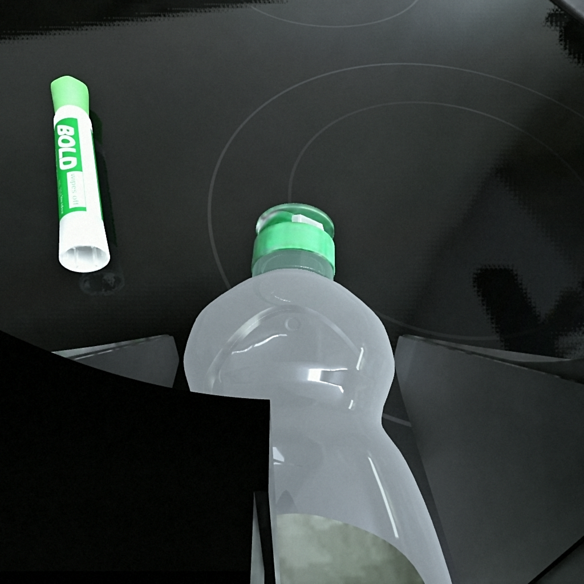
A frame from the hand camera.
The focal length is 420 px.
Q: Which one's nearer, the point at (x=273, y=230) or the point at (x=368, y=189)? Reply in plain English.
A: Comparing how far the point at (x=273, y=230) and the point at (x=368, y=189) are from the camera, the nearer is the point at (x=273, y=230).
Q: What's the depth to the point at (x=317, y=567)? Reply in plain English.
A: Seen from the camera, the point at (x=317, y=567) lies at a depth of 3.3 in.
Q: I'd like the distance from the camera to the point at (x=370, y=580). Reply in plain English.
A: The z-distance from the camera to the point at (x=370, y=580) is 3.4 in.
Q: What depth would a depth sensor at the camera report for the point at (x=439, y=315)? Reply in plain English.
A: The camera is separated from the point at (x=439, y=315) by 7.0 in.
Q: Which would the camera see as farther away: the point at (x=527, y=55) or the point at (x=493, y=262)? Reply in plain English.
A: For the point at (x=527, y=55) versus the point at (x=493, y=262), the deeper object is the point at (x=527, y=55).
Q: I'm wondering how far the point at (x=273, y=230) is from the point at (x=439, y=315). Reply in plain English.
A: Straight-line distance, the point at (x=439, y=315) to the point at (x=273, y=230): 3.2 in.
Q: The point at (x=527, y=55) is how far from the point at (x=493, y=262)? Reply in plain English.
A: The 3D distance between the point at (x=493, y=262) and the point at (x=527, y=55) comes to 7.1 in.
Q: how far is it the point at (x=368, y=189) to the point at (x=370, y=580)
Reply in plain English.
A: Measured in 3D, the distance from the point at (x=368, y=189) to the point at (x=370, y=580) is 6.7 in.
